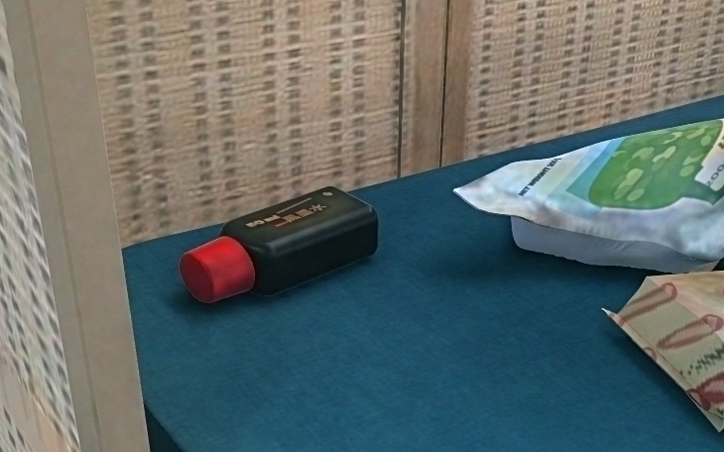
Please compare the small black bottle at pixel (281, 254) and the beige package at pixel (713, 349) and say which is nearer to the camera.
1) the beige package
2) the small black bottle
1
I want to know how far the spot at pixel (335, 31) is from the camera.
1) 101.4 cm
2) 145.6 cm
1
Estimate how far from the lens the spot at pixel (646, 246) is.
1) 61.2 cm
2) 116.8 cm
1
What depth does the camera see the spot at pixel (580, 360) at?
1) 28.8 cm
2) 55.2 cm
2
Distance from camera: which is greater, the spot at pixel (22, 413) or the spot at pixel (230, 17)?
1) the spot at pixel (22, 413)
2) the spot at pixel (230, 17)
2
Can you tell how far the spot at pixel (133, 321) is from the camera?
1) 38.2 cm
2) 25.3 cm
3) 57.7 cm
3
Say the depth of the spot at pixel (45, 206).
1) 12.5 cm
2) 42.4 cm
3) 78.0 cm
4) 23.0 cm
2
